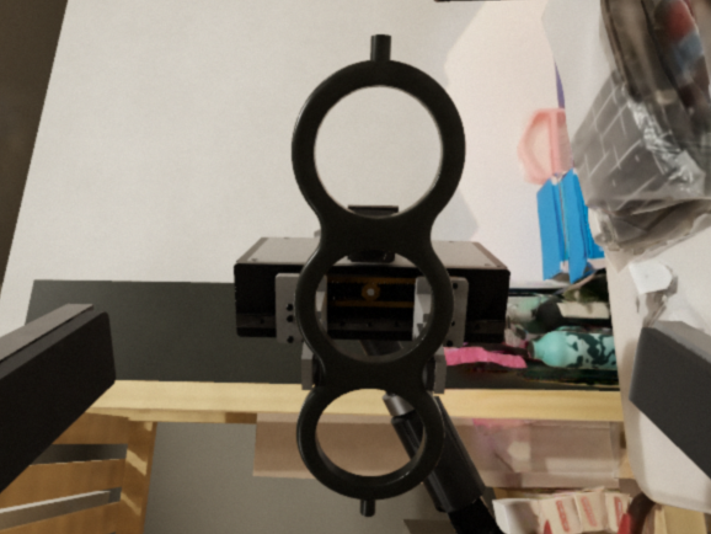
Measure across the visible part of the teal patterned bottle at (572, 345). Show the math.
True span ≈ 6.6 cm
Edges: (572, 368), (573, 331)
Apparent span = sqrt((573 - 572)^2 + (368 - 331)^2) = 37 px
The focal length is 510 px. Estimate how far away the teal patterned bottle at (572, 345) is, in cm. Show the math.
Distance = focal length * true span / apparent span = 510 * 6.6 / 37 = 91.0 cm
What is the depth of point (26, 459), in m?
0.061
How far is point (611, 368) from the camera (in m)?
0.881
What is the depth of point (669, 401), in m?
0.070
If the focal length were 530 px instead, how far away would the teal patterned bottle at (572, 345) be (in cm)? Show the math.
Distance = focal length * true span / apparent span = 530 * 6.6 / 37 = 94.5 cm
